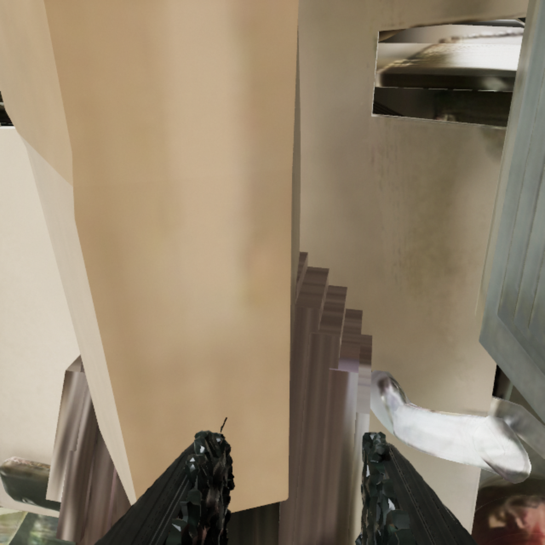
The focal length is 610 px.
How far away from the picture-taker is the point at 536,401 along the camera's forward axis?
0.159m

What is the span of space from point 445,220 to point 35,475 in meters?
0.199

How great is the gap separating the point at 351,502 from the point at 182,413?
0.069 meters

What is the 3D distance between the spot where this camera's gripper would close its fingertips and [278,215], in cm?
4.2

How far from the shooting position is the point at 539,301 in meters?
0.140

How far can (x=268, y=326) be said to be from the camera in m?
0.118

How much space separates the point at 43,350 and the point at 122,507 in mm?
80

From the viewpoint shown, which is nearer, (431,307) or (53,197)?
(53,197)

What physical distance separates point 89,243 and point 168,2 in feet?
0.131

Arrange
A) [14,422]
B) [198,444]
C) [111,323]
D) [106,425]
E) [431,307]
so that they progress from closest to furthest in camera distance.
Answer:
[198,444]
[111,323]
[106,425]
[431,307]
[14,422]

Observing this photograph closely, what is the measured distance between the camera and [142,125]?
0.095 meters

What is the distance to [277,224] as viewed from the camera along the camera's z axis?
10.8 centimetres

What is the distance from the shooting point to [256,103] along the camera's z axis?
0.097 metres

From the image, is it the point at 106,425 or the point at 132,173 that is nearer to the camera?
the point at 132,173

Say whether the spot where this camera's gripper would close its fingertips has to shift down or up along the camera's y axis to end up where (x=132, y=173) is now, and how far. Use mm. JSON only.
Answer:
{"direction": "up", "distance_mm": 47}

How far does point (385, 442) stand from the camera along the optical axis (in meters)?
0.087

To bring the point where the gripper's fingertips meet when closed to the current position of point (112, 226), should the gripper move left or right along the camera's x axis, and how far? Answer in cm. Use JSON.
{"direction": "left", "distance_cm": 3.0}

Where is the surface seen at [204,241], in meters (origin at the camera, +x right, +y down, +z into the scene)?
(-0.012, -0.005, 0.106)

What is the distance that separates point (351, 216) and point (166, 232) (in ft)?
0.303

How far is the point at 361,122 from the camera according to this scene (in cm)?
17.2

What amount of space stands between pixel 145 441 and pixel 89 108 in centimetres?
6.8

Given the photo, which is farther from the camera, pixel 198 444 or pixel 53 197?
pixel 53 197

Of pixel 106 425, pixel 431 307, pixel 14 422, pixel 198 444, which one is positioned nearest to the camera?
pixel 198 444

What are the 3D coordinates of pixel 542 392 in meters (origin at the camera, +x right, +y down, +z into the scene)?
(0.069, 0.031, 0.158)

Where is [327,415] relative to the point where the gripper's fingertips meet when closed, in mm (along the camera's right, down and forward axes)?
(12, 9, 72)

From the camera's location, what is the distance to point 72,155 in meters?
0.096

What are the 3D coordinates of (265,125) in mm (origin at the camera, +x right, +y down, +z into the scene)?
(-1, -24, 99)
